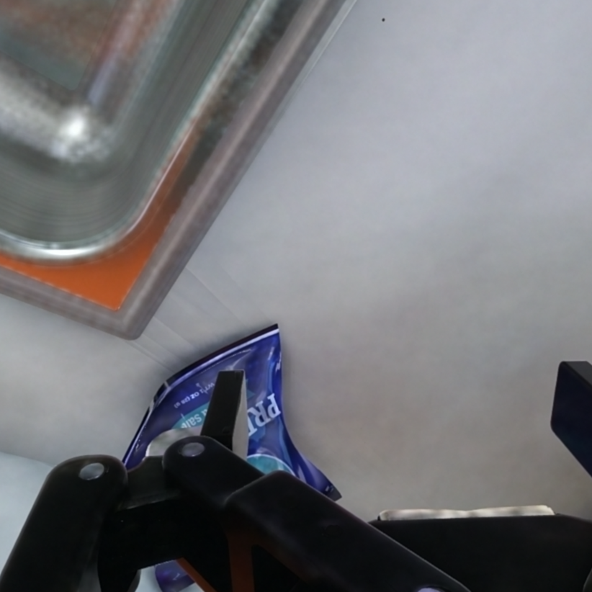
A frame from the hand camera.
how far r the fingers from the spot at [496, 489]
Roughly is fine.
approx. 40 centimeters
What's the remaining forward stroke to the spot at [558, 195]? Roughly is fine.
approx. 18 centimeters
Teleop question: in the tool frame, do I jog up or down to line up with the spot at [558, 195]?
up
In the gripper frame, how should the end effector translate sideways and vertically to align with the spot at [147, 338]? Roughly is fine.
11 centimeters to the left; 5 centimeters down
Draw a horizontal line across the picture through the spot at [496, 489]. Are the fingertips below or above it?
above
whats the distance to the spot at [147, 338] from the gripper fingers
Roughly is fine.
approx. 20 centimeters
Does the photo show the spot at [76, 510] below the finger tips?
yes
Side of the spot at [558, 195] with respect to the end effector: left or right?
right
